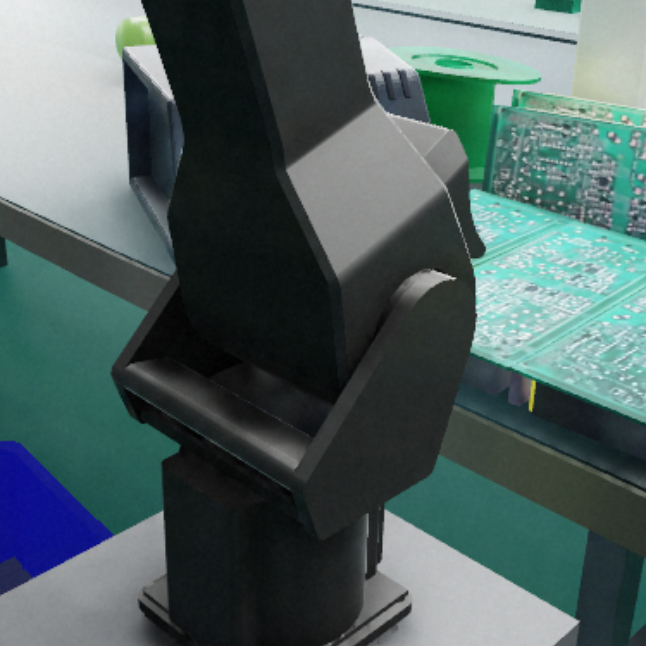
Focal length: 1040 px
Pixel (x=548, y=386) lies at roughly 17.2 inches from the camera.
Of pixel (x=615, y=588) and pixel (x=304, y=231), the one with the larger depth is pixel (x=615, y=588).
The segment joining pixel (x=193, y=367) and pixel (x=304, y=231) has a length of 3.6 inches.
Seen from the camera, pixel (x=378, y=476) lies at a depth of 11.0 inches.
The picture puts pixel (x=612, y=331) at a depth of 18.6 inches.
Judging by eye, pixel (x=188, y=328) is 12.6 inches from the camera.
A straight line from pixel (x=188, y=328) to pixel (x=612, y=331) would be 9.0 inches long.
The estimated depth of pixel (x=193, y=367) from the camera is 12.9 inches.
